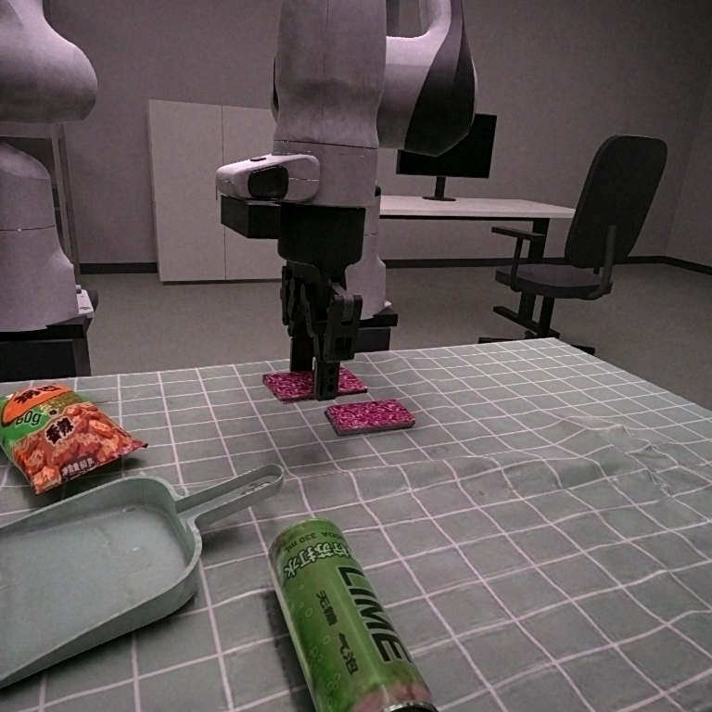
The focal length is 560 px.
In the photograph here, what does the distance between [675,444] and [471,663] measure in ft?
1.32

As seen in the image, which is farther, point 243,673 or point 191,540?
point 191,540

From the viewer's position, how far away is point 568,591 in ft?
1.32

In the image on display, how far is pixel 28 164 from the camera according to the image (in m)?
0.77

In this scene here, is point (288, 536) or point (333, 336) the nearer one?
point (288, 536)

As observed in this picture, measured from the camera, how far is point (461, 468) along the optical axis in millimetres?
535

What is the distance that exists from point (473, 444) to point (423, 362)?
231 millimetres

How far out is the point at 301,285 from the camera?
0.49m

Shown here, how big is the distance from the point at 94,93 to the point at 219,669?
0.75 m

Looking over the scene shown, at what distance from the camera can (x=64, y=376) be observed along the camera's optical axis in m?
0.84

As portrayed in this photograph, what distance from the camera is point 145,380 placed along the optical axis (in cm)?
70.1

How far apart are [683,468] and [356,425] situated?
1.095 ft

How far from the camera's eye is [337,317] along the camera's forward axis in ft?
1.49

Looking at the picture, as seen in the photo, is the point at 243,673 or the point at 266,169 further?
the point at 266,169

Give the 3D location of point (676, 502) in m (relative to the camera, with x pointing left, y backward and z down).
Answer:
(-0.293, -0.516, 0.134)

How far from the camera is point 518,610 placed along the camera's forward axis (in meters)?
0.39

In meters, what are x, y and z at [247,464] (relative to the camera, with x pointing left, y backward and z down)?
(0.103, -0.537, 0.104)
